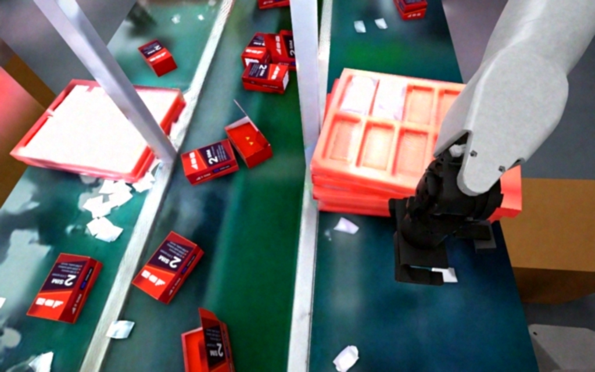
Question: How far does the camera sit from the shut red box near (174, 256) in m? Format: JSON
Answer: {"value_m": 0.736}

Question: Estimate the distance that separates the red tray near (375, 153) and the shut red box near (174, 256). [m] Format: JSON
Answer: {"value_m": 0.523}

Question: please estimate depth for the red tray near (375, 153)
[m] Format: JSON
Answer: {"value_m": 0.704}

